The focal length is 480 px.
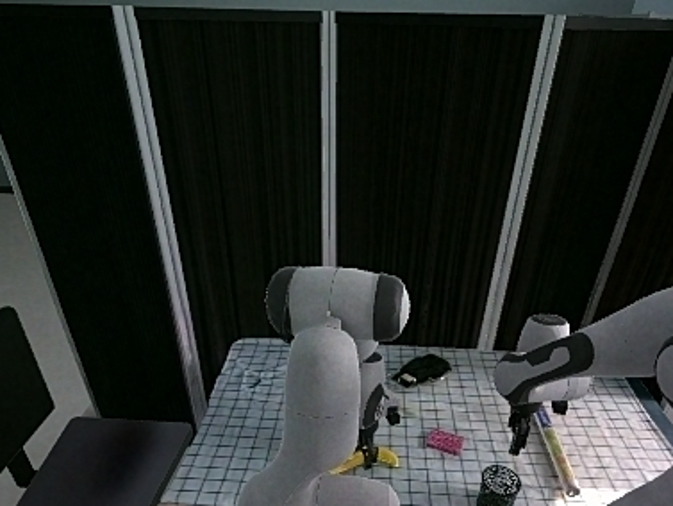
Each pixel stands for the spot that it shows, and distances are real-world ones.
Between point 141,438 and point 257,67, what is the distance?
129.3 centimetres

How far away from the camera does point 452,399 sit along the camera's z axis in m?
1.446

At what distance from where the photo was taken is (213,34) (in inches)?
60.36

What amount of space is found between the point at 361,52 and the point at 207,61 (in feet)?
1.551

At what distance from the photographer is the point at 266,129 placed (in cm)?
168.5

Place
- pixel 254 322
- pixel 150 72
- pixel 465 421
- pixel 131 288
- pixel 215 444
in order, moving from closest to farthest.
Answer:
1. pixel 215 444
2. pixel 465 421
3. pixel 150 72
4. pixel 131 288
5. pixel 254 322

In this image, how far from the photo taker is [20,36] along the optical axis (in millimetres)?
1556

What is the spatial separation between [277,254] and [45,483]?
1.081 m

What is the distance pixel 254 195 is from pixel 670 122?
56.91 inches

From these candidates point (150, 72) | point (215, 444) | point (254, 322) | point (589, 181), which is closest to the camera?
point (215, 444)

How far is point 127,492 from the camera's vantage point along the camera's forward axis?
4.629 feet

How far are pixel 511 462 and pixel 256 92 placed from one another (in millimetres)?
1356

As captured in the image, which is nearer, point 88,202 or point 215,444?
point 215,444

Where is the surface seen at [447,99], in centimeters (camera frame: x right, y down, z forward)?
(33.6, -45.4, 152.0)

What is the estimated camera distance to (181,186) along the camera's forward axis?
1666 millimetres

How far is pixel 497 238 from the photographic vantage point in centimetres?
157.5

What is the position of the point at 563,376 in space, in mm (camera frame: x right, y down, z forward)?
(366, 198, 744)

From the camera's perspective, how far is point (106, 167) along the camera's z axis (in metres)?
1.643

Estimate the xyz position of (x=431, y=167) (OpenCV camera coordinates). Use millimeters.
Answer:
(311, -273, 1616)

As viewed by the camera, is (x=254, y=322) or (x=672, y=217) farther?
(x=254, y=322)

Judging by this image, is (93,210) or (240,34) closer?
(240,34)

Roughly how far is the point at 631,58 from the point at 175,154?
4.734ft

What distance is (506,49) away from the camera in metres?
1.393
